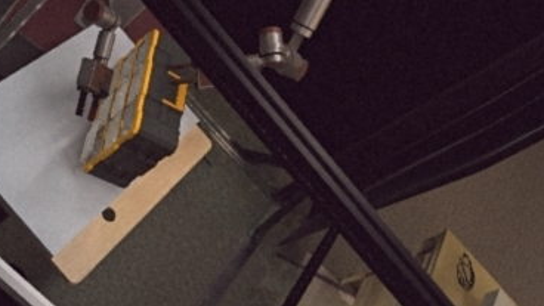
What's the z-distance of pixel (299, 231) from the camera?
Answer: 3.72 m
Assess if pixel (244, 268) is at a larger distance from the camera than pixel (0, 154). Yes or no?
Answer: yes
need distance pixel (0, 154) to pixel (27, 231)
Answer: 0.23 m
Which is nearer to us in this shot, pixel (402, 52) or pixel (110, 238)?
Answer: pixel (110, 238)
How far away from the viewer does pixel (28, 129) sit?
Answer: 2.42 m
